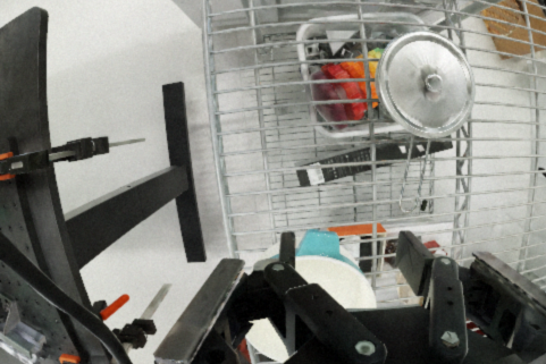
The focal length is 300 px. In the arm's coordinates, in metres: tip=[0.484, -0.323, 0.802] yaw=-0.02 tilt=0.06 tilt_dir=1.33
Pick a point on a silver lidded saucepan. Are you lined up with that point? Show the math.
Silver lidded saucepan: pixel (414, 85)
Where the gripper would land: (297, 146)
Gap right in the picture ~ 0.076 m
Gap up in the picture ~ 0.107 m
Picture right, in the arm's axes = (cos(yaw), sin(yaw)) = (cos(-0.02), sin(-0.02)) = (1.000, -0.020)
Picture up, in the arm's axes = (-sin(yaw), cos(yaw)) = (0.020, 1.000)
Move = gap right * picture right + gap up * picture up = 0.076 * (1.000, -0.020) + 0.107 * (0.020, 1.000) = (0.078, 0.105) m
Goal = tip + move = (0.484, -0.323) + (0.078, 0.105) = (0.562, -0.218) m
Length of the move = sqrt(0.078**2 + 0.105**2) = 0.131 m
Lined up (within 0.02 m)? 0.131 >= 0.02, so no
